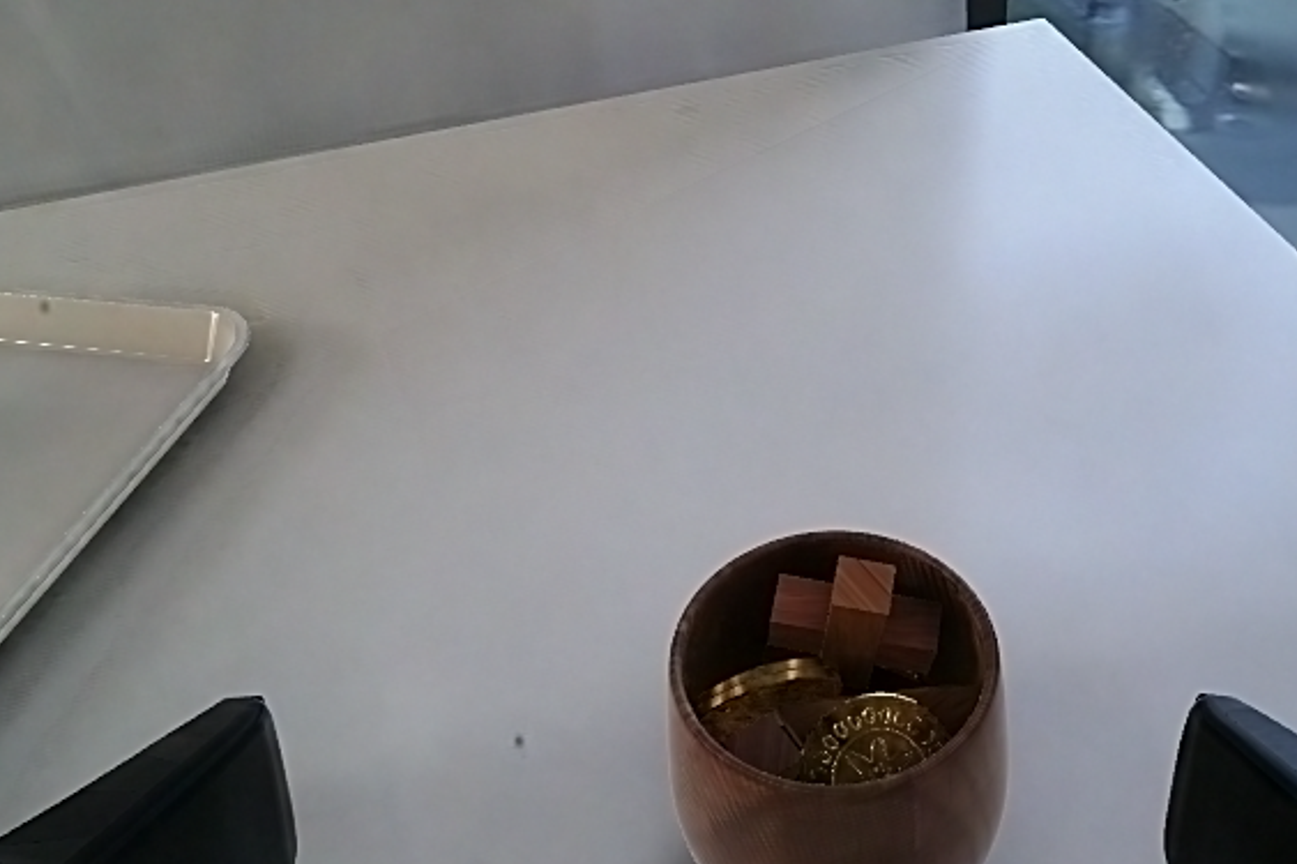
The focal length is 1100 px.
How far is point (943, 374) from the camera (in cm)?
40.1
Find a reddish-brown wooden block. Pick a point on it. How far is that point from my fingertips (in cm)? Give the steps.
Where the fingertips would meet: pixel (739, 770), depth ≈ 12.6 cm
Reddish-brown wooden block: pixel (798, 602), depth ≈ 23.6 cm
Forward = object depth − fingertip depth = 23.6 − 12.6 = 11.0 cm
Right of the fingertips ≈ 1.0 cm
Down from the fingertips ≈ -1.3 cm
Total distance = √(forward² + right² + down²) = √(11.0² + 1.0² + (-1.3)²) = 11.1 cm
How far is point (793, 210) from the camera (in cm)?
48.5
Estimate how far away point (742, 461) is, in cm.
37.7
